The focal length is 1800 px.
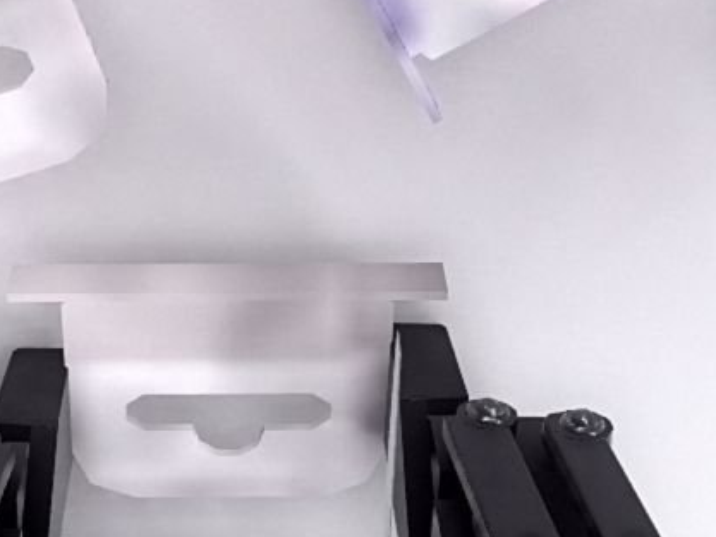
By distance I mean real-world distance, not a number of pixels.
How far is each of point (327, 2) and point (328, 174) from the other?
2.2 cm

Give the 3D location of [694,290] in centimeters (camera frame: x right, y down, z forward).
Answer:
(4.2, 0.3, 22.7)

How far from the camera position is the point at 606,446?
19.4cm

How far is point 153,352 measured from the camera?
0.219 metres

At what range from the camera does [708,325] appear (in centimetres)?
23.0

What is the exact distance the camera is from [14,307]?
0.223 meters

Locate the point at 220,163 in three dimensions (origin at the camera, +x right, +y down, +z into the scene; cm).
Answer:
(-1.6, -1.3, 21.5)

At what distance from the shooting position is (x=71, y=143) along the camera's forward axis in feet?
0.690

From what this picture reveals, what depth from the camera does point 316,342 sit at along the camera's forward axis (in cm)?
22.0

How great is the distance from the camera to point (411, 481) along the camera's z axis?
20.1cm

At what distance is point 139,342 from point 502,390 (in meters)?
0.048

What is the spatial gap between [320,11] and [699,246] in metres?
0.056

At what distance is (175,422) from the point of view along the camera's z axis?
0.233m

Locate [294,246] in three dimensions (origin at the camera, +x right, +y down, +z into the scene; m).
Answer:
(-0.008, -0.003, 0.221)

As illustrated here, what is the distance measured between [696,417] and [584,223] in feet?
0.108

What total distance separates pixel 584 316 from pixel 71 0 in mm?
76

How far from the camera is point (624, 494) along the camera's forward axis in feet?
0.606
